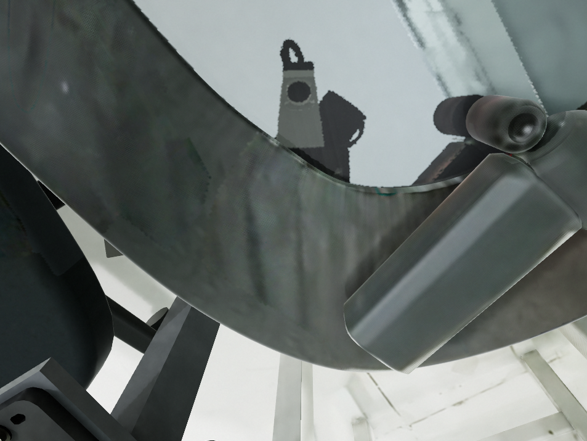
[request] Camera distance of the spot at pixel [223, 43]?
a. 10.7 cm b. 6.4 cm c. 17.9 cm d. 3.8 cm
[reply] c
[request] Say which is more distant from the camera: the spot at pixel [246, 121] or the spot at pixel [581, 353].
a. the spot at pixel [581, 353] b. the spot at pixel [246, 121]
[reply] a
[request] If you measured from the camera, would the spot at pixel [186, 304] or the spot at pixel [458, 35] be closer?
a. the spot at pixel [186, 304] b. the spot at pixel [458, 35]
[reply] b
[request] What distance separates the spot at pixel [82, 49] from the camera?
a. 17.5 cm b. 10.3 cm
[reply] a
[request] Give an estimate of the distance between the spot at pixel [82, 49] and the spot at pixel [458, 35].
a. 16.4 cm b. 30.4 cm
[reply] a
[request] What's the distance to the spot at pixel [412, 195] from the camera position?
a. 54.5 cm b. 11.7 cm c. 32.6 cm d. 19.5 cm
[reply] d
